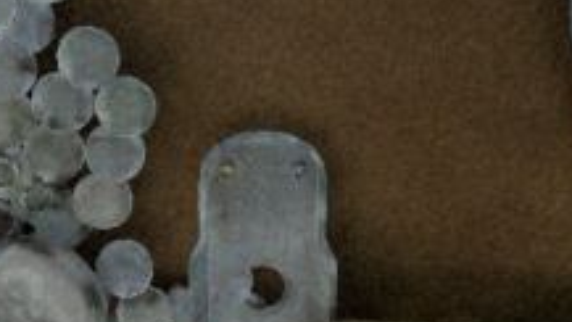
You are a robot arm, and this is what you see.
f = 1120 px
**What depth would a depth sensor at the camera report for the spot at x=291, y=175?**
0.213 meters

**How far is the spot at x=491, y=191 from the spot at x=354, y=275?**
0.033 meters

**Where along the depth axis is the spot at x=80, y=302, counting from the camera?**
0.202 meters

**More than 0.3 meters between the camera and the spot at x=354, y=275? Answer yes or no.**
no

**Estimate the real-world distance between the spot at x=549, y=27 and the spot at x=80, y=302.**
0.097 meters

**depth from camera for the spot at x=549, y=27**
0.199 meters

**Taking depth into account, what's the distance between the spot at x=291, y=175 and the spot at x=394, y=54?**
0.030 meters

